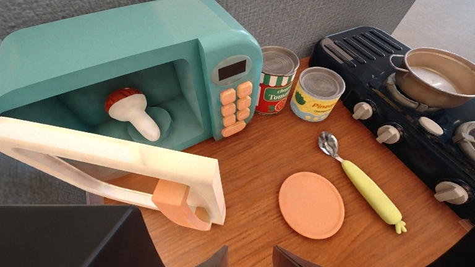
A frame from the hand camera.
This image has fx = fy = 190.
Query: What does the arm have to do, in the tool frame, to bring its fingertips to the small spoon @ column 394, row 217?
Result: 6.8 in to the right, 2.4 in down, 3.6 in forward
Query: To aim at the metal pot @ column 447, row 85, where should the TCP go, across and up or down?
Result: 11.7 in to the right, 2.9 in up
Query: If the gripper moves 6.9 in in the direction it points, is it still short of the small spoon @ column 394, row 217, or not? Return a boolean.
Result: false
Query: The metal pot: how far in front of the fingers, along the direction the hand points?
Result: 8.0 in
